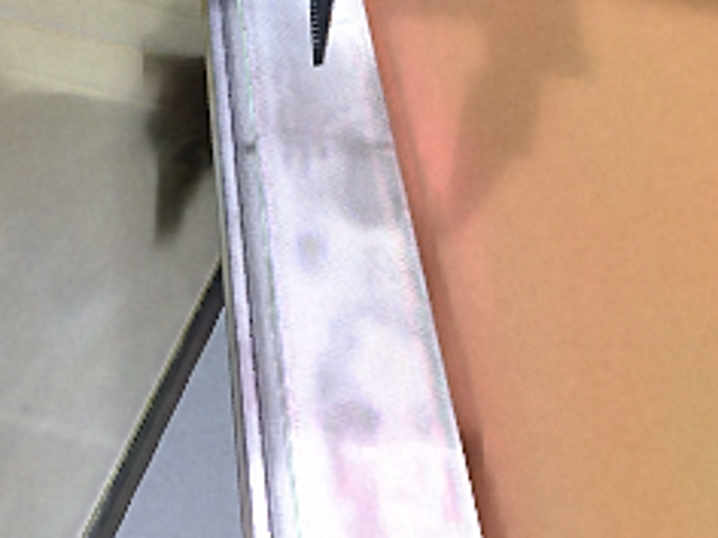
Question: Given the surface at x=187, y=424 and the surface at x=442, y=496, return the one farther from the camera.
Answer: the surface at x=187, y=424

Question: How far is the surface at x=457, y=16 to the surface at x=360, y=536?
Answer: 19.3 cm

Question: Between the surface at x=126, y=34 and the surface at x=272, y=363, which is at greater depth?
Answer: the surface at x=126, y=34

